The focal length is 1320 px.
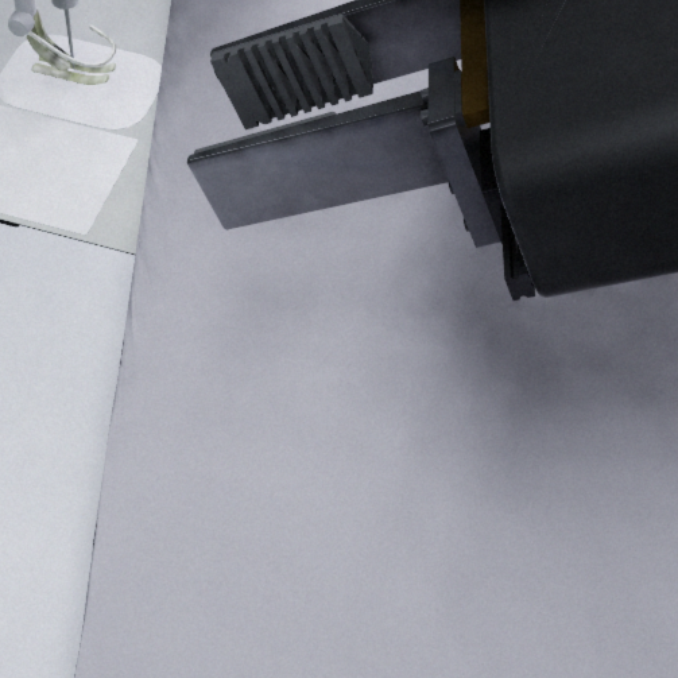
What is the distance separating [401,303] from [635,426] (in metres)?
0.079

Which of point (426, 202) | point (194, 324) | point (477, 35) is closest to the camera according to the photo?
point (477, 35)

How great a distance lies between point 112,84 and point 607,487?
8.77 inches

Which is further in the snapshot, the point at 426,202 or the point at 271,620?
the point at 426,202

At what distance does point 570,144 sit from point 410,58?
0.338 feet

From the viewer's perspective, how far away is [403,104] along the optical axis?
307 millimetres

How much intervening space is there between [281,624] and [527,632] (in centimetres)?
6.4

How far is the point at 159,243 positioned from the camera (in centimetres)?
41.5

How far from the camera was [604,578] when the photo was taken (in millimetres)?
355

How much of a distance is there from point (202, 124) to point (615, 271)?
0.208 m

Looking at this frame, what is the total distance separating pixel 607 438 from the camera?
1.252 feet

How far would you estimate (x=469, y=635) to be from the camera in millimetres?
342

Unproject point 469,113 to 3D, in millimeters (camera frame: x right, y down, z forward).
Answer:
(28, -49, 286)

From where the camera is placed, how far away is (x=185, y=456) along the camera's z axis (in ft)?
1.210

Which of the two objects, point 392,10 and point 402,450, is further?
point 402,450

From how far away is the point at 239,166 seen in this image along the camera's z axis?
12.72 inches

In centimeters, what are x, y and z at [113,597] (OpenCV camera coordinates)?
(-5.8, 6.7, 34.2)

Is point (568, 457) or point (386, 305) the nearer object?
point (568, 457)

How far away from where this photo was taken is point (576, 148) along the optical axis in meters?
0.262

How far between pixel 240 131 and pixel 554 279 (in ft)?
0.632

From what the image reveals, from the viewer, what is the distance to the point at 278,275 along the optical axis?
1.347 feet

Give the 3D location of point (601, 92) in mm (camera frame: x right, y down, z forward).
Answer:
(53, -50, 267)

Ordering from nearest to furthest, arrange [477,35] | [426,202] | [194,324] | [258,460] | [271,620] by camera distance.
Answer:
[477,35], [271,620], [258,460], [194,324], [426,202]
